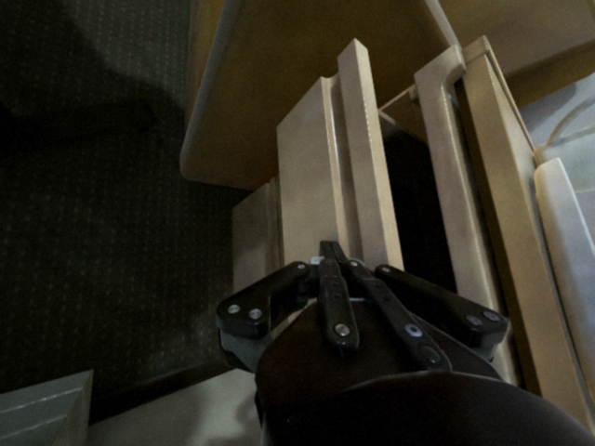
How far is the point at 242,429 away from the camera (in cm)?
36.2

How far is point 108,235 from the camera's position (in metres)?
0.54

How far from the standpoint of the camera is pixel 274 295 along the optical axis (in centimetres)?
9.9

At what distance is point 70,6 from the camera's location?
0.59m

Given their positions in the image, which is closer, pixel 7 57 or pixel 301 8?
pixel 301 8

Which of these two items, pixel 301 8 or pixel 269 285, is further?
pixel 301 8

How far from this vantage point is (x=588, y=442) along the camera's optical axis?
3.0 cm

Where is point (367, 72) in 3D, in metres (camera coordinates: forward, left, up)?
(0.170, -0.061, 0.130)

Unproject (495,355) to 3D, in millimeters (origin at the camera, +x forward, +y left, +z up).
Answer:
(149, -150, -100)

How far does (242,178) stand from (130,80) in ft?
1.60

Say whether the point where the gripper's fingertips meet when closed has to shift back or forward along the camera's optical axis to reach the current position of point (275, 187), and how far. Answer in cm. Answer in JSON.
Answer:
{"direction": "forward", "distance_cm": 26.1}

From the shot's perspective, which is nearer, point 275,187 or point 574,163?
point 574,163

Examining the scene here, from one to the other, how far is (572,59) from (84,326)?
1254mm

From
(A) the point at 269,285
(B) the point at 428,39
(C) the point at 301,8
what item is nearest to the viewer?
(A) the point at 269,285

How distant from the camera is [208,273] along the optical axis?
673 mm

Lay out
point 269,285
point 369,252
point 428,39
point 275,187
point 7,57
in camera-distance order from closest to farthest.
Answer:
point 269,285 < point 369,252 < point 428,39 < point 275,187 < point 7,57

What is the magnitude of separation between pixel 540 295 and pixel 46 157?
91.9 cm

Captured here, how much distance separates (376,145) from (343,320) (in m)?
0.13

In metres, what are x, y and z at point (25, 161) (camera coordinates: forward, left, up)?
(0.482, 0.665, 0.151)

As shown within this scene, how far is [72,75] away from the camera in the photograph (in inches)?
22.10

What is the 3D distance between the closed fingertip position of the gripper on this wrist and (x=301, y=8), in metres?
0.26

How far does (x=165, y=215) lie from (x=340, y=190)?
2.114 feet

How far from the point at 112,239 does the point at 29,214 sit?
0.16 m

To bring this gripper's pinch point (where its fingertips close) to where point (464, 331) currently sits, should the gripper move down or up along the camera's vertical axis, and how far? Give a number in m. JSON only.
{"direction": "down", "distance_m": 0.020}

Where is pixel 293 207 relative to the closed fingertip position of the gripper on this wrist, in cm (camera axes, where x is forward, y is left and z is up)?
(6.0, 3.2, 4.2)

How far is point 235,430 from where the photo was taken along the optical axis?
36.1cm

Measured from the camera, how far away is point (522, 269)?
0.15 meters
